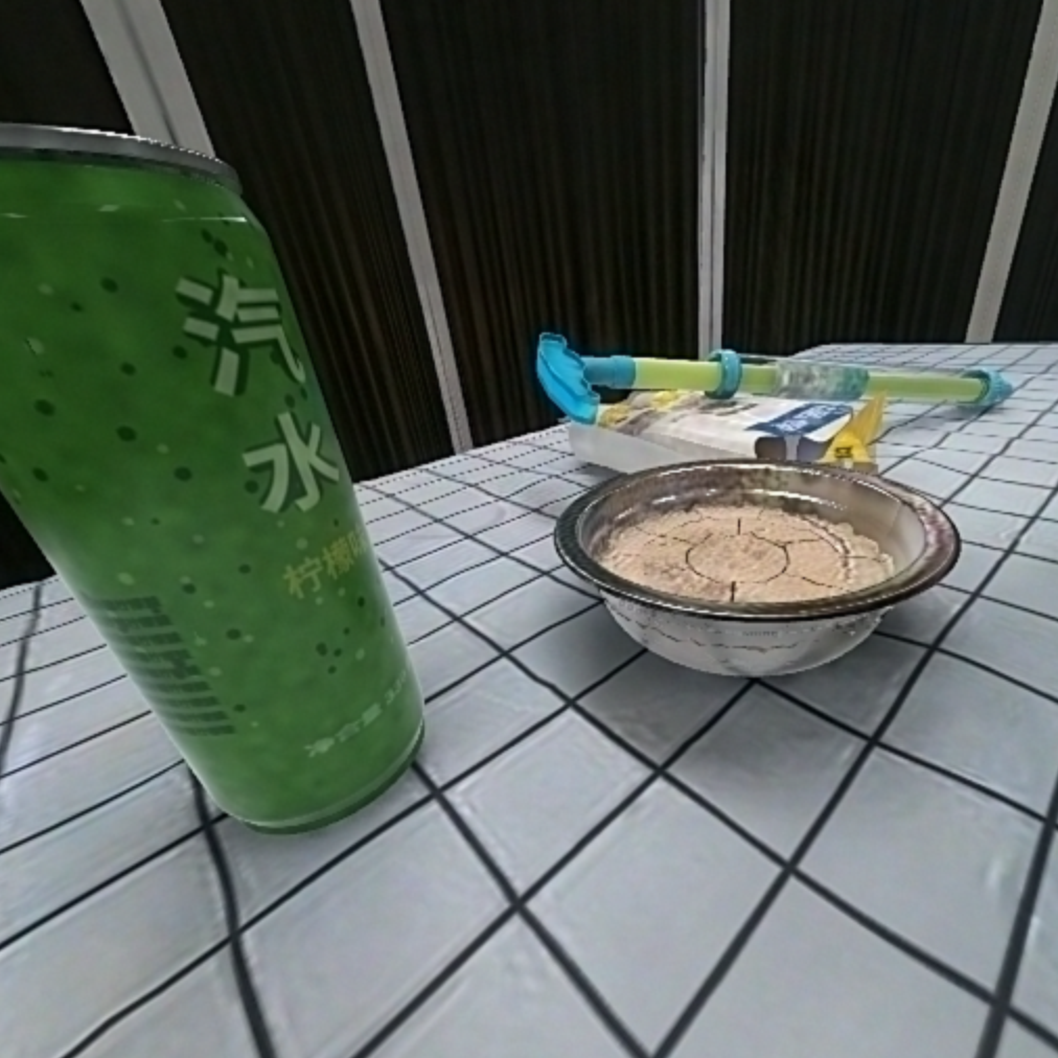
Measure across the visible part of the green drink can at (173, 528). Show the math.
Physical span ≈ 13.3 cm
Edge pixels: (37, 125), (276, 833)
Span in pixels = √((276 - 37)² + (833 - 125)²) = 747 px
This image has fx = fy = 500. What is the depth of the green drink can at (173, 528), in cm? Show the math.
Distance = focal length × physical span / span in pixels = 500 × 13.3 / 747 = 8.9 cm
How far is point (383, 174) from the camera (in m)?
0.821
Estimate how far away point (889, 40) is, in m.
0.745
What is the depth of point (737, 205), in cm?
82.8
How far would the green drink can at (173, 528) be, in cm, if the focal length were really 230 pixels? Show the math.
Distance = focal length × physical span / span in pixels = 230 × 13.3 / 747 = 4.1 cm
